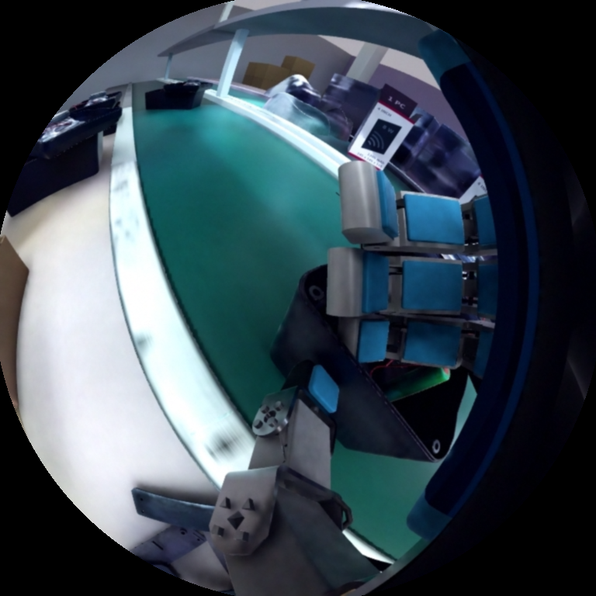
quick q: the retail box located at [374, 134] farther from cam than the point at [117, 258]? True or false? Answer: true
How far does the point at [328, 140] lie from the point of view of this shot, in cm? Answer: about 72.7 centimeters
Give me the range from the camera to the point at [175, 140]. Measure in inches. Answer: about 13.7 inches
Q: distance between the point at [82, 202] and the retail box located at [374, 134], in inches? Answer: about 34.9 inches
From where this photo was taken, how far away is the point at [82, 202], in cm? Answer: about 17.4 centimeters
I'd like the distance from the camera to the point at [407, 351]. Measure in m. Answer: about 0.103 meters
